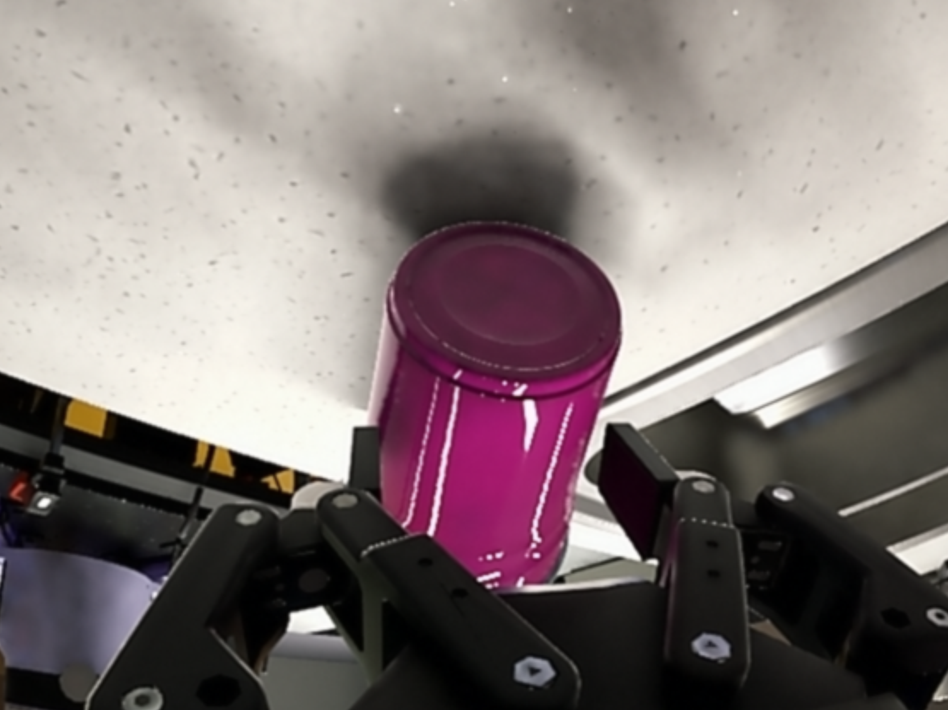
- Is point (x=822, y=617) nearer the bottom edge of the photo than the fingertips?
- Yes
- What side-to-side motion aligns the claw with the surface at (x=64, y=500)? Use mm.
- Left 276 mm
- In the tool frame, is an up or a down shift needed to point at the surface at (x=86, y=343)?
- Up
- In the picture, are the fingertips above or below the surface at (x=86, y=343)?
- Below
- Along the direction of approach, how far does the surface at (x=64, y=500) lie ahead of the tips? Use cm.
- 24.1 cm
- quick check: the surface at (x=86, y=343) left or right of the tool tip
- Left
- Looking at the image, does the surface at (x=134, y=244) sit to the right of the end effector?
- No
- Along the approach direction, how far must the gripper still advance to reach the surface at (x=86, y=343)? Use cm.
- 5.3 cm
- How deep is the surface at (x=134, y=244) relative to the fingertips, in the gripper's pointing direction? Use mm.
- 21 mm
